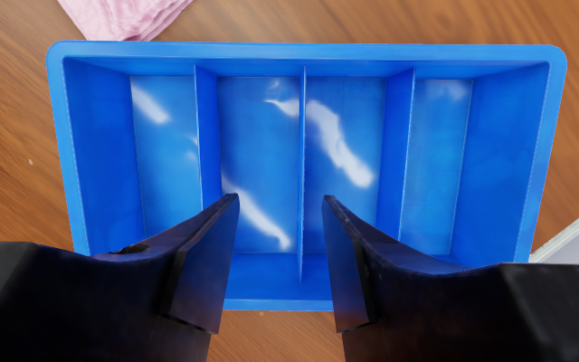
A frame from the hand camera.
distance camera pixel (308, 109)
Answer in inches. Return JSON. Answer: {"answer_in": 10.7}
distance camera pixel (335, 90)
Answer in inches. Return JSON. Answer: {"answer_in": 10.5}
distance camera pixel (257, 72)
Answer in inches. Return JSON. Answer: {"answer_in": 9.6}
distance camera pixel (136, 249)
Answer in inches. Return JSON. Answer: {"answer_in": 3.0}
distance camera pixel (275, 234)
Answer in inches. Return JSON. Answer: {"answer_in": 11.7}
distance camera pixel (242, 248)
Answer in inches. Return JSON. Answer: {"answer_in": 11.9}
